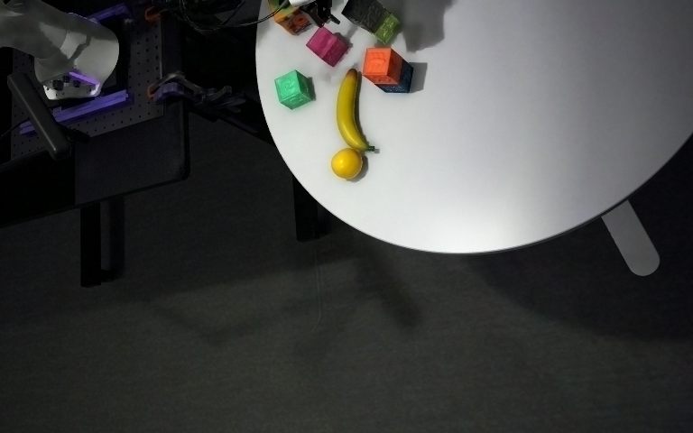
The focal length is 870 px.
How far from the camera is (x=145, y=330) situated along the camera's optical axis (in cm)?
283.1

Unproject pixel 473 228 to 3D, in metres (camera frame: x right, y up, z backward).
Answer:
(0.233, -0.022, -1.591)

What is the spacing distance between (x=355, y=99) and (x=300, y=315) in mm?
978

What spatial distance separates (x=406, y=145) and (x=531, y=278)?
0.746 metres

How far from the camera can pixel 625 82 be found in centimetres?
151.3

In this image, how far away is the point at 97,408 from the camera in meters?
2.862

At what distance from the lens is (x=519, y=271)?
7.489ft

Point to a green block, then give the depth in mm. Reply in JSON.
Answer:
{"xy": [290, 87], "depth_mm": 1778}

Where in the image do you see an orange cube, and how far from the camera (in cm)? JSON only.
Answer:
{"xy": [390, 63], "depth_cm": 162.8}

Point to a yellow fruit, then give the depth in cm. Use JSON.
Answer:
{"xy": [343, 165], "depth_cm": 168.2}

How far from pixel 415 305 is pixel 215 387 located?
0.705m

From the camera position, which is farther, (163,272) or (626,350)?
(163,272)

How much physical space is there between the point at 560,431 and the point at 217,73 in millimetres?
1591

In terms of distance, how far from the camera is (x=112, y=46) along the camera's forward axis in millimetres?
1895

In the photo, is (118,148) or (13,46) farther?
(118,148)

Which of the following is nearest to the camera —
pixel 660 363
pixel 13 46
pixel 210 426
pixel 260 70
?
pixel 13 46

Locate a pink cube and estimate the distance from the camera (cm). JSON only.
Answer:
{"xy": [325, 44], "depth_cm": 176.1}

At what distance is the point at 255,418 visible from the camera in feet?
8.433

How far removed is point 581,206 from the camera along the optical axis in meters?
1.506

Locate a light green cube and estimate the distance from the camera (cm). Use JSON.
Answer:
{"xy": [387, 25], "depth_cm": 172.1}

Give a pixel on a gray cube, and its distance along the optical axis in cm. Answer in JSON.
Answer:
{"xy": [363, 18], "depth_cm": 166.3}

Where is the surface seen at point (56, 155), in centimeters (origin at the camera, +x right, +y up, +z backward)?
(-45.8, 9.6, -136.8)

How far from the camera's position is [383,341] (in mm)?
2427
